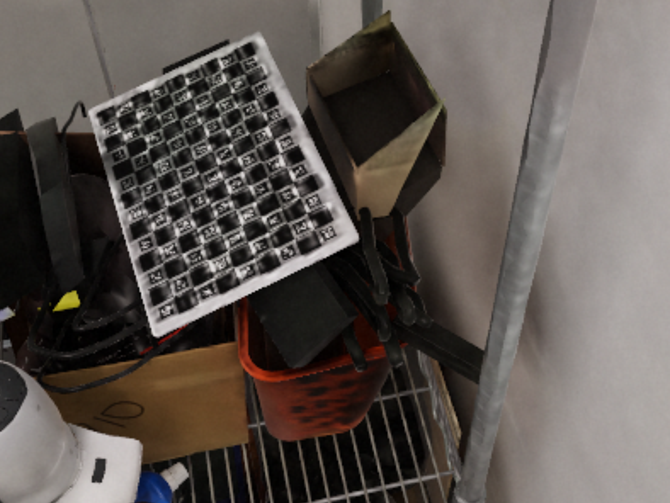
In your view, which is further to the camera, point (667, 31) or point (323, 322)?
point (323, 322)

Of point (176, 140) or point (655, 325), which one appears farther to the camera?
point (176, 140)

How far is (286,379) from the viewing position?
36.67 inches

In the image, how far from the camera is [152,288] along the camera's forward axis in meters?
0.90

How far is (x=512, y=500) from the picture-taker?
122.2cm

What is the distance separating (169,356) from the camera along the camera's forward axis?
0.95 metres

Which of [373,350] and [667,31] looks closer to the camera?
[667,31]

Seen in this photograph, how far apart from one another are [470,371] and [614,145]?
290 mm

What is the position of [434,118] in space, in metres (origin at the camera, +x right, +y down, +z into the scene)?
(0.092, -0.124, 0.903)

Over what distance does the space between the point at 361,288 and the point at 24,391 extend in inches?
11.64

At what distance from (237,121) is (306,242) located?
17.0cm

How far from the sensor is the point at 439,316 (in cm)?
142.0

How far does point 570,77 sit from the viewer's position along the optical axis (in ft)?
1.82

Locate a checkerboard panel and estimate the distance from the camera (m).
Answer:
[201, 237], 0.915 m

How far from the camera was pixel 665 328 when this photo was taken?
68.0 cm

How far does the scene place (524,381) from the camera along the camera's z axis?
1057 millimetres

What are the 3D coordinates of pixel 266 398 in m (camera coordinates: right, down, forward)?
(-0.068, 0.145, 0.999)

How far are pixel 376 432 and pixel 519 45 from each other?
2.511 feet
